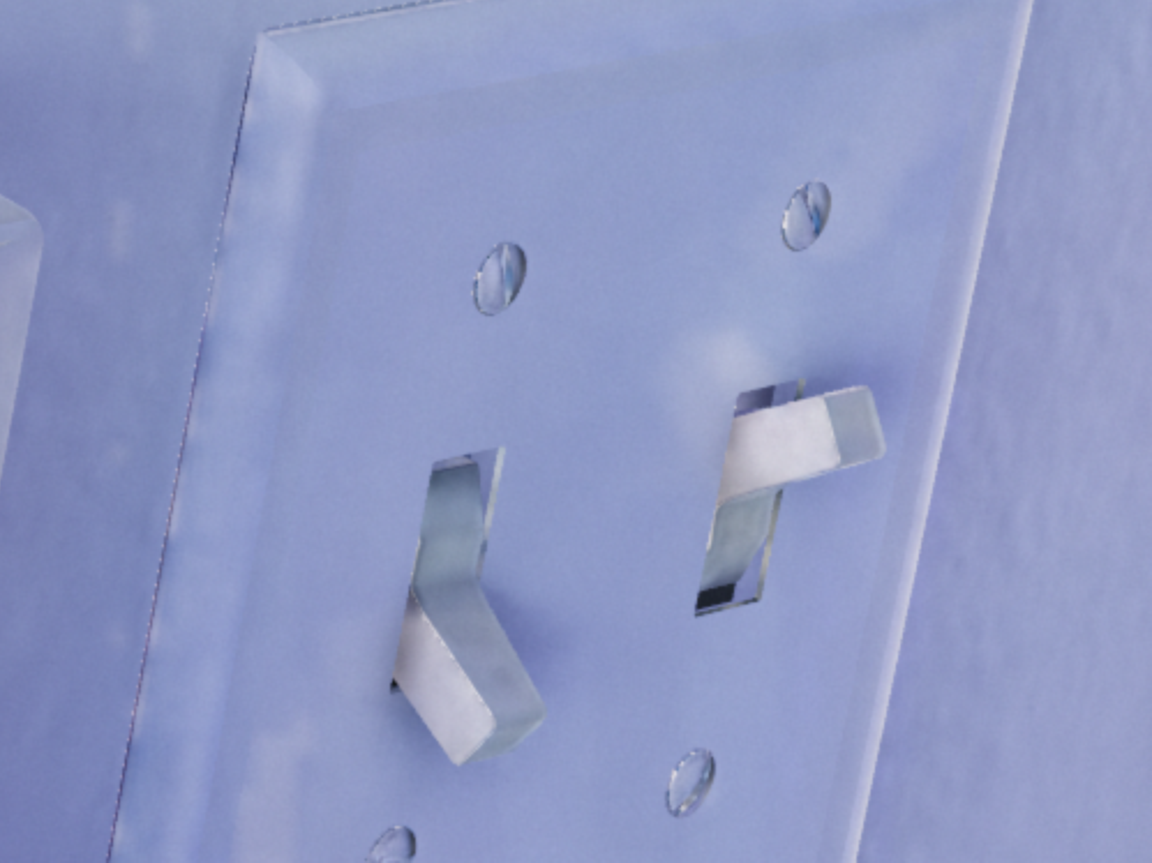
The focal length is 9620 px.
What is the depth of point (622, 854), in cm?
94.7
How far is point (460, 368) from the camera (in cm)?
89.9
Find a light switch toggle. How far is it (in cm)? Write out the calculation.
Pixel: (483, 693)
Edge pixels: (422, 524), (488, 758)
Span in the image = sqrt((488 - 422)**2 + (758 - 524)**2) = 243 px
Physical span ~ 2.3 cm
Distance = focal length * physical span / span in the image = 9620 * 2.3 / 243 = 91.1 cm
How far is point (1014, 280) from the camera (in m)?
0.975
